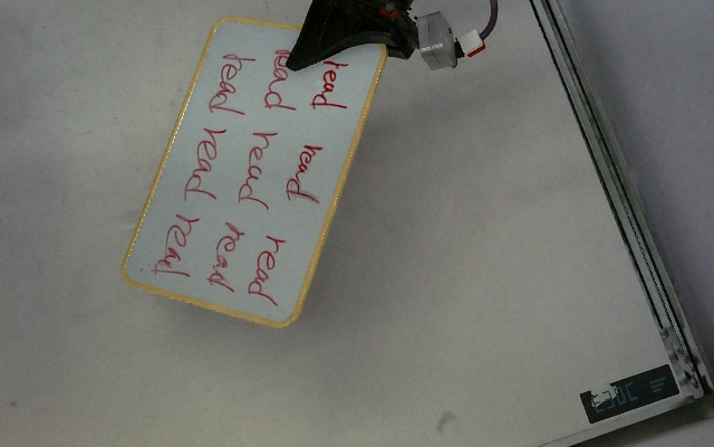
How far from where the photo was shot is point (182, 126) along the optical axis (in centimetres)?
114.9

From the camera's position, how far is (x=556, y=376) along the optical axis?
125.2 centimetres

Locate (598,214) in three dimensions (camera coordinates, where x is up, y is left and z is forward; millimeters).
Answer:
(11, -283, 1301)

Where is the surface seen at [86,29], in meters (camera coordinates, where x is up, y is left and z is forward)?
(0.227, 0.317, 1.303)

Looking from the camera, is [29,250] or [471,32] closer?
[471,32]

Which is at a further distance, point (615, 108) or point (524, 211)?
point (615, 108)

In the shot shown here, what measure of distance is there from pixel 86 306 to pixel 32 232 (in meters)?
0.104

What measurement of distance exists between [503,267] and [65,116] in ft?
1.746

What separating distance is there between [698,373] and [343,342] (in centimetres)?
43.5

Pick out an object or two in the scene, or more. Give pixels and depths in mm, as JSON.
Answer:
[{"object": "whiteboard", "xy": [244, 207], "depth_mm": 1087}]

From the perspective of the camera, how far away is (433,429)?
4.024 feet

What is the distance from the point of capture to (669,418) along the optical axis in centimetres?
133.4

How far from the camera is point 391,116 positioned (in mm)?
1308

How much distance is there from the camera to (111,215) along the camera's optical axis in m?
1.254

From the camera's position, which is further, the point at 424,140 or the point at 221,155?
the point at 424,140

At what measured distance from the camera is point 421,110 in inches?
51.69

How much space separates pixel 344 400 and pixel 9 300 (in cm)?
38.4

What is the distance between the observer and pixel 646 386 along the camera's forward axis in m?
1.257
